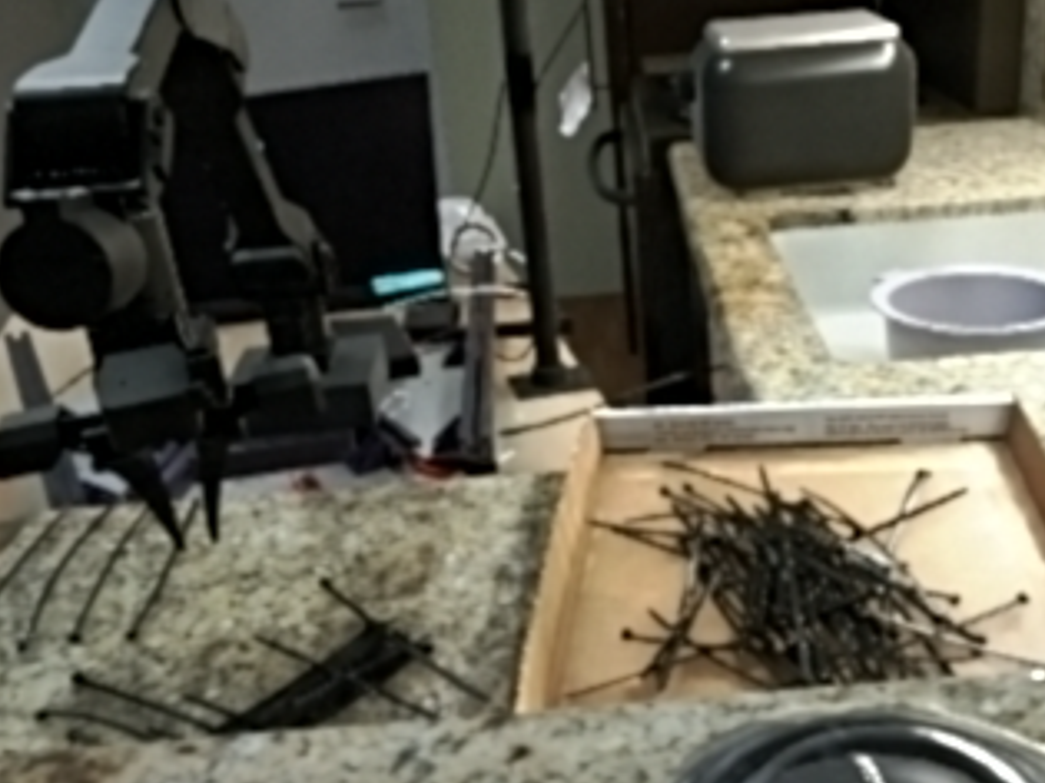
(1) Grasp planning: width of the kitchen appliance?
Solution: 0.29 m
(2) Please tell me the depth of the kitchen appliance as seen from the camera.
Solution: 1.62 m
